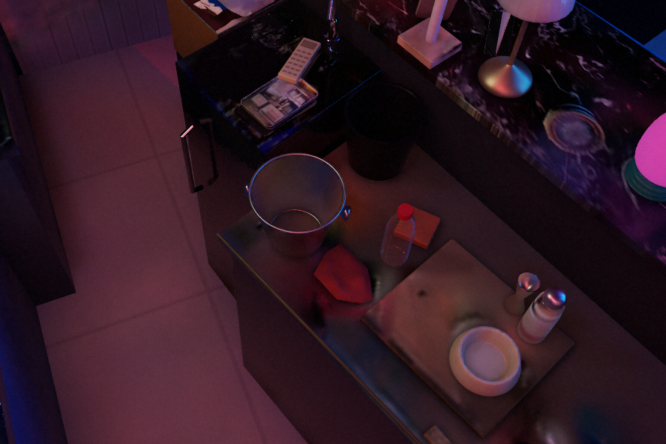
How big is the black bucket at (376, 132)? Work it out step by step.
True size ~ 22.2 cm
Opposite edges: (385, 81), (385, 179)
Size in pixels = 179 - 81 = 98 px
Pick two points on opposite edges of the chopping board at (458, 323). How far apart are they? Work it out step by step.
True size ~ 32.3 cm
Opposite edges: (408, 275), (529, 392)
Size in pixels = sqrt((529 - 408)**2 + (392 - 275)**2) = 168 px
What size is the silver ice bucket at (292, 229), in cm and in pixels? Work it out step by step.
True size ~ 20.0 cm
Opposite edges: (277, 156), (322, 241)
Size in pixels = sqrt((322 - 277)**2 + (241 - 156)**2) = 96 px
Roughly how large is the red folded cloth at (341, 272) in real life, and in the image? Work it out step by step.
True size ~ 13.7 cm
Opposite edges: (324, 255), (368, 300)
Size in pixels = sqrt((368 - 324)**2 + (300 - 255)**2) = 63 px
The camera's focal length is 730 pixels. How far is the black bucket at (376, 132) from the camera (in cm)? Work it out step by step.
Distance from the camera = focal length * true size / size in pixels = 730 * 22.2 / 98 = 165.4 cm
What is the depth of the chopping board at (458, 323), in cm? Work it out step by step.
Distance from the camera = focal length * true size / size in pixels = 730 * 32.3 / 168 = 140.4 cm
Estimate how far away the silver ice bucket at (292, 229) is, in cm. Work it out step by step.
Distance from the camera = focal length * true size / size in pixels = 730 * 20.0 / 96 = 152.1 cm
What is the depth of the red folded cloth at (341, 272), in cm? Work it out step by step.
Distance from the camera = focal length * true size / size in pixels = 730 * 13.7 / 63 = 158.7 cm
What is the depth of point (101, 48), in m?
3.000
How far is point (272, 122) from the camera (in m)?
1.574
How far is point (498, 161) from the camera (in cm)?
153.6
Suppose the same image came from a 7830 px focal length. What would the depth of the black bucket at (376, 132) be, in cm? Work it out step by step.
Distance from the camera = focal length * true size / size in pixels = 7830 * 22.2 / 98 = 1773.7 cm
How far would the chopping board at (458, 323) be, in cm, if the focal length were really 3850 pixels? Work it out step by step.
Distance from the camera = focal length * true size / size in pixels = 3850 * 32.3 / 168 = 740.2 cm
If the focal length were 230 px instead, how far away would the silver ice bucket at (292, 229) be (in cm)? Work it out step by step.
Distance from the camera = focal length * true size / size in pixels = 230 * 20.0 / 96 = 47.9 cm
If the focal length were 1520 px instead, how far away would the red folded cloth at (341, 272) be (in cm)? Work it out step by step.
Distance from the camera = focal length * true size / size in pixels = 1520 * 13.7 / 63 = 330.5 cm
